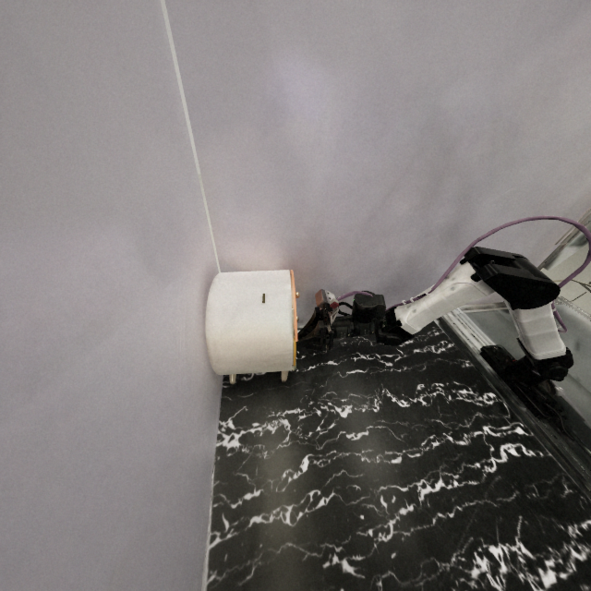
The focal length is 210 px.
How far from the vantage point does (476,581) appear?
333 millimetres

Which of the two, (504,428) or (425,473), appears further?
(504,428)

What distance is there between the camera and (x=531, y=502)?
40.4cm

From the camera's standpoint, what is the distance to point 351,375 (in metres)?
0.576

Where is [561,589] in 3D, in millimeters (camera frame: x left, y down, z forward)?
(-411, 454, 331)

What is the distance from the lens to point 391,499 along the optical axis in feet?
1.305

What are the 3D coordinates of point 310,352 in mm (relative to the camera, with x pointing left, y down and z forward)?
(-44, 165, 623)

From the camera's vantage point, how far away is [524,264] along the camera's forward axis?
1.285 ft

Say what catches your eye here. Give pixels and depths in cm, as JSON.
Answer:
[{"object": "white drawer box", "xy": [257, 338], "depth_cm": 42.1}]

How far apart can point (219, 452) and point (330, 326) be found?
0.348 meters

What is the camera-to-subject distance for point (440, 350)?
0.653 m

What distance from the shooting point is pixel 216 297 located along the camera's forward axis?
42.3 cm

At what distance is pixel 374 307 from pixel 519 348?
578mm

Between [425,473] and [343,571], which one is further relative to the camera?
[425,473]

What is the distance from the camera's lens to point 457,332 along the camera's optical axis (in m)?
0.715

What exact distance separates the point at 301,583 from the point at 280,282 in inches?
18.95

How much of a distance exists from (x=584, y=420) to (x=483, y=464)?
32.5 centimetres

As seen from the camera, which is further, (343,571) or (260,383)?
(260,383)
